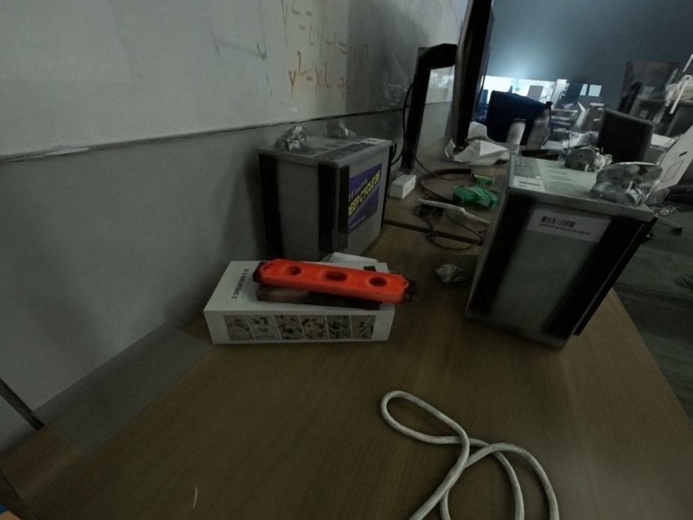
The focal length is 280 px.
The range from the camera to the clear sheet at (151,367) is 0.340 m.
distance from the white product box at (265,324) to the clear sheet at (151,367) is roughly 0.135 m
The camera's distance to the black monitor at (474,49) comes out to 0.506 m.
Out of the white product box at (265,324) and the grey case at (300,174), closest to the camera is the white product box.
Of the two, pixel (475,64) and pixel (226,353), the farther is pixel (475,64).
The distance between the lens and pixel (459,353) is 0.371 m.
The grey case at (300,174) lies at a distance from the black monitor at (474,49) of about 0.405 m.
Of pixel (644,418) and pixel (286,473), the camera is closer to pixel (286,473).
